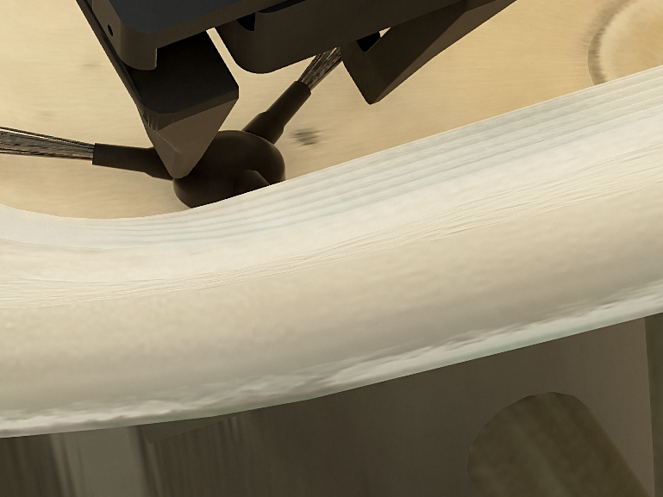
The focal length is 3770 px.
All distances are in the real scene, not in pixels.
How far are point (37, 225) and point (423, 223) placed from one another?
121 millimetres

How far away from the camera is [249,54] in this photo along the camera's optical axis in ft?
2.537

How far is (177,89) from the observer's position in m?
0.777

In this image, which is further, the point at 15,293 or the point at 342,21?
the point at 342,21

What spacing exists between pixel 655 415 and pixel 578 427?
7.22 inches

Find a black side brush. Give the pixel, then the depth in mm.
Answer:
[226,170], 852 mm

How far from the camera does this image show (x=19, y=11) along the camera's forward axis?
922 millimetres

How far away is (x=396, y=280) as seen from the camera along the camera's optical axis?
516 millimetres

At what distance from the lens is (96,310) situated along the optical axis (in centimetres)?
51.4

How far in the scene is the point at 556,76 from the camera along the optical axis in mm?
908

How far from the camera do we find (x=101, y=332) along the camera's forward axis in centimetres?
51.2

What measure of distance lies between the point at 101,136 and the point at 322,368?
378 mm

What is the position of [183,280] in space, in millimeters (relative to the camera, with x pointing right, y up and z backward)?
(-20, -4, -517)

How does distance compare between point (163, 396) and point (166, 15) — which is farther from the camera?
point (166, 15)

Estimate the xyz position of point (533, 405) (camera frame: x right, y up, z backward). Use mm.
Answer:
(62, -48, -1160)

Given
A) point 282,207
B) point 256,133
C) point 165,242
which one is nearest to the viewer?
point 165,242

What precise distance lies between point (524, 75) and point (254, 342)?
40.3 cm

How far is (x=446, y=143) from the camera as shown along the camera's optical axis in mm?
689
